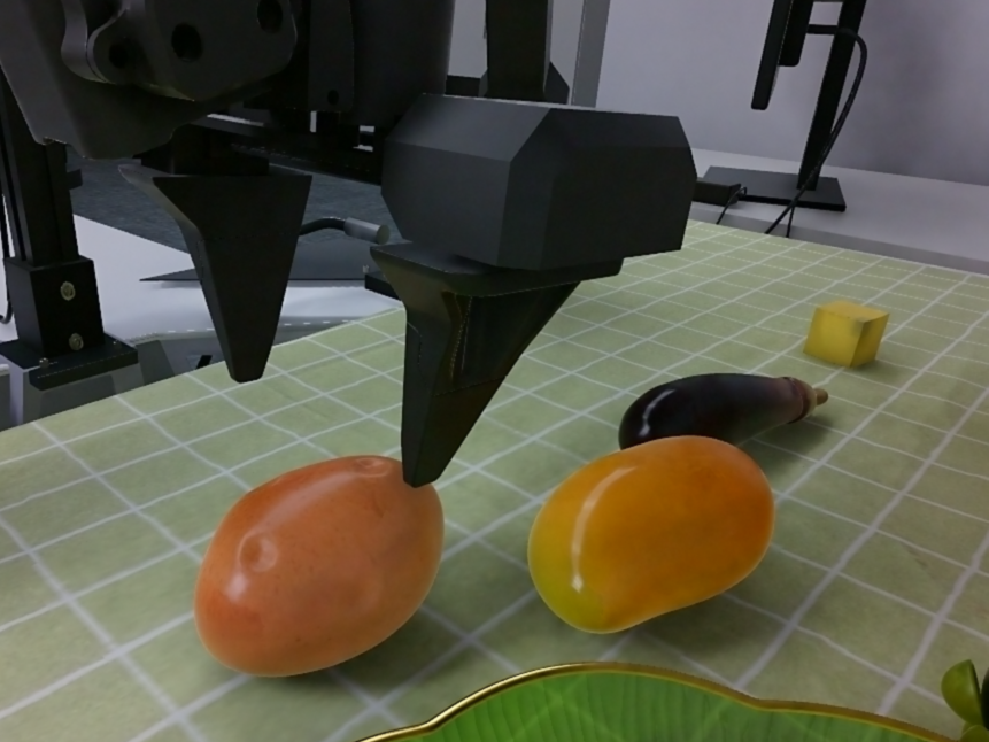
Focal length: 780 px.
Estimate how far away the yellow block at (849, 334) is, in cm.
51.6
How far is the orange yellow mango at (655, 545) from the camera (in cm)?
27.4
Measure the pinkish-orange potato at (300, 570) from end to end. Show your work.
True span ≈ 8.7 cm
Opposite edges: (194, 601), (444, 530)
Span in pixels = √((444 - 194)² + (601 - 530)²) = 260 px
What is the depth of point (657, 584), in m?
0.257
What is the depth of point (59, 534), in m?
0.330
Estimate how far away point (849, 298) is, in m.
0.678
